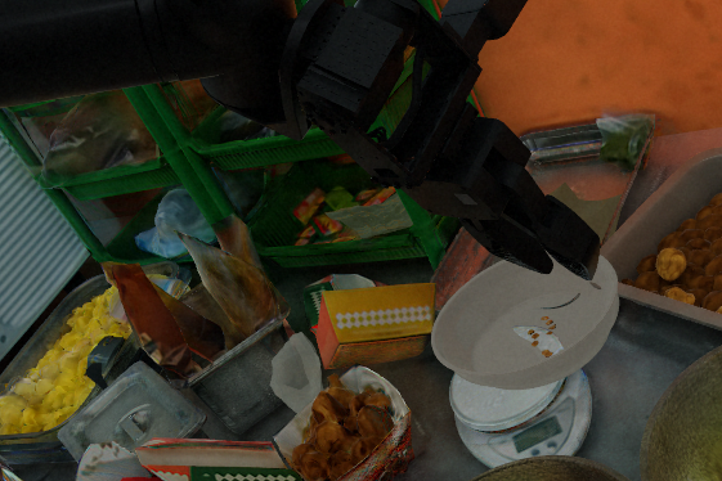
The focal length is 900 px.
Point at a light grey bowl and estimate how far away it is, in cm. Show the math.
Location: (467, 327)
Edge pixels: (431, 342), (618, 303)
Span in pixels = sqrt((618 - 431)^2 + (342 - 303)^2) = 191 px
True span ≈ 16.5 cm
Depth = focal length * true span / span in pixels = 900 * 16.5 / 191 = 77.7 cm
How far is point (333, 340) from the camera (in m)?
0.817
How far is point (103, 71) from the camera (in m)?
0.550
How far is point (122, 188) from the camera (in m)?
1.175
